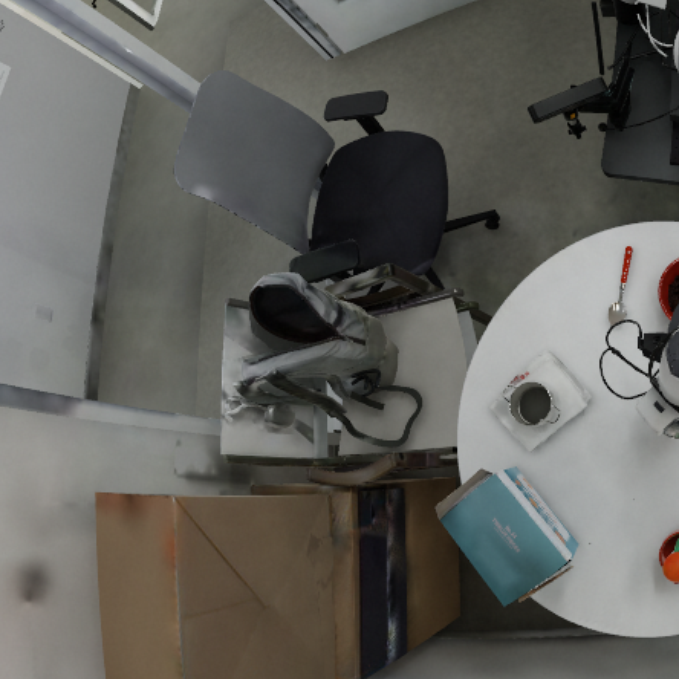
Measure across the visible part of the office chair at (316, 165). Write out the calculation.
True span ≈ 89.1 cm
Endpoints: (204, 79), (435, 257)
Apparent span = √((435 − 204)² + (257 − 79)²) = 292 px
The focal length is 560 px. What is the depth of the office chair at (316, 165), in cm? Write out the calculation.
Depth = focal length × true span ÷ apparent span = 560 × 89.1 ÷ 292 = 170.9 cm
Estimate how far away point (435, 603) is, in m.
1.64
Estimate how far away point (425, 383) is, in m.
1.54
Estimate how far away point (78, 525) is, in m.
1.17
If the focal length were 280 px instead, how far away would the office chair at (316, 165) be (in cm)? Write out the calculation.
Depth = focal length × true span ÷ apparent span = 280 × 89.1 ÷ 292 = 85.4 cm
